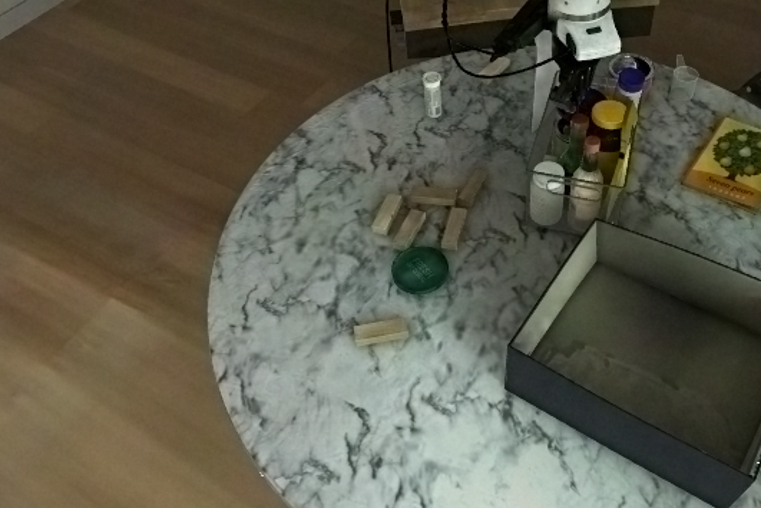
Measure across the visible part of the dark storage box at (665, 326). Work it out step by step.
Real size ≈ 28.9 cm
Opposite edges: (616, 451), (694, 254)
Size in the image = √((694 − 616)² + (451 − 254)²) = 212 px
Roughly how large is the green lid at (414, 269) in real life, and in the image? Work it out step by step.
Real size ≈ 8.8 cm
Opposite edges: (391, 269), (448, 269)
Size in the image = 448 − 391 = 57 px
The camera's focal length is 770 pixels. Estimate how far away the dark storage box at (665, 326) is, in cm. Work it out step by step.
Distance from the camera = focal length × real size ÷ size in the image = 770 × 28.9 ÷ 212 = 105.0 cm
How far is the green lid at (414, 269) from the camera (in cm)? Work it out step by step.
Distance from the camera = focal length × real size ÷ size in the image = 770 × 8.8 ÷ 57 = 118.9 cm
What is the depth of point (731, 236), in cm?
122.0
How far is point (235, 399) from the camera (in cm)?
104.5
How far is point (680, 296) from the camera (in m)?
1.134
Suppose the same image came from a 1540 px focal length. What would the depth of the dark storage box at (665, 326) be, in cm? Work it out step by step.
Distance from the camera = focal length × real size ÷ size in the image = 1540 × 28.9 ÷ 212 = 209.9 cm
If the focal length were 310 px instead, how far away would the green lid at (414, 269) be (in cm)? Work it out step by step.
Distance from the camera = focal length × real size ÷ size in the image = 310 × 8.8 ÷ 57 = 47.9 cm
